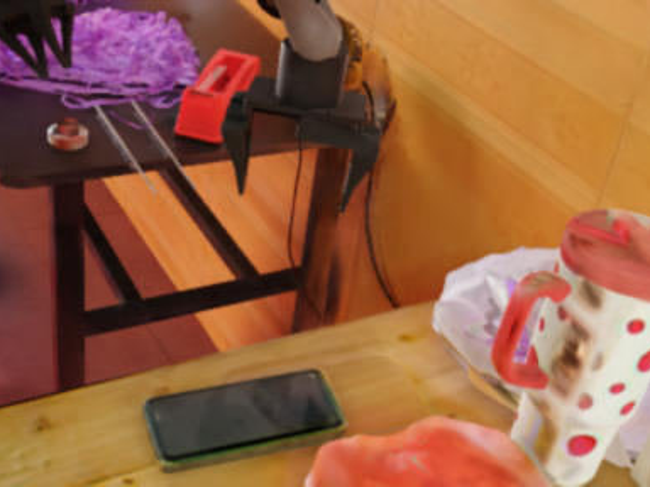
Next: the white cup at (x=579, y=327) or the thin rod at (x=126, y=151), which is closer to the camera? That would be the white cup.
Which sits closer to the camera, the spot at pixel (x=569, y=447) or the spot at pixel (x=447, y=315), in this frame? The spot at pixel (x=569, y=447) is closer.
Guess how far the phone at (x=190, y=433) is from the lens. Give it in centimetres. Around 80.4 cm.
Does the spot at pixel (x=478, y=366) appear closer to the camera than the spot at pixel (x=144, y=22) in this picture? Write 1 for yes and 0 for no. 1
farther from camera: the spot at pixel (x=203, y=109) than the spot at pixel (x=598, y=428)? Write 1 for yes and 0 for no. 1
how far is it the phone at (x=190, y=433) to the thin rod at (x=126, y=151)
Give it in centimetres. roughly 46.1 cm
What's the depth of the spot at pixel (x=236, y=445) in this frame in centimetres? About 80.0 cm.
